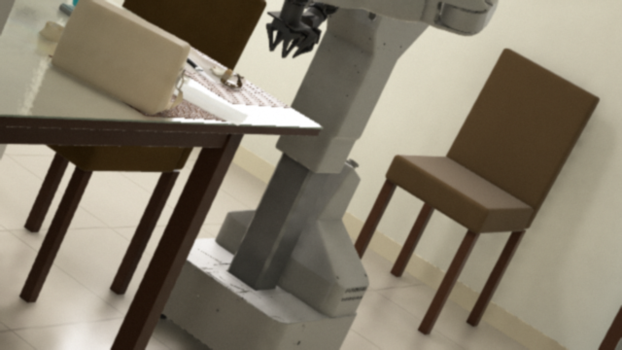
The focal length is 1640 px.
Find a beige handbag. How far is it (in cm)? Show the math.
Pixel: (141, 79)
Endpoints: (99, 89), (135, 15)
Apparent size = sqrt((135 - 99)**2 + (89 - 15)**2) = 82 px
Physical size ~ 19.6 cm
Depth = focal length * physical size / apparent size = 1640 * 19.6 / 82 = 392.0 cm
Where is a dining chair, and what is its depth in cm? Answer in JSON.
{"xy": [505, 208], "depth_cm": 612.0}
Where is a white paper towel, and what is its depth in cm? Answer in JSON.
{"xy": [189, 94], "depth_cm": 416.3}
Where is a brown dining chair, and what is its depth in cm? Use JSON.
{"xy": [75, 189], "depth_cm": 465.2}
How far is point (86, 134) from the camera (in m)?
3.742
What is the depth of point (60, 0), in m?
4.567
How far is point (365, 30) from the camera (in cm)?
471.8
